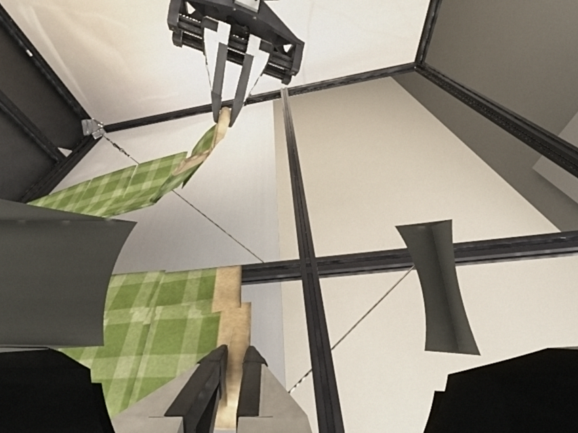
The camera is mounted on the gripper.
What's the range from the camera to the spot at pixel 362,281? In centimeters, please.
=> 139.2
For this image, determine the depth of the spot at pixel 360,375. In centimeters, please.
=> 109.6
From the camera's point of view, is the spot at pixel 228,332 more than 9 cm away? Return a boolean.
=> true
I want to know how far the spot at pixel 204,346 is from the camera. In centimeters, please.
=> 16.8
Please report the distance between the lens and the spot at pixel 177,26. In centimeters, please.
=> 22.9
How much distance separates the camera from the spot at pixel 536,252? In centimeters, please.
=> 26.6
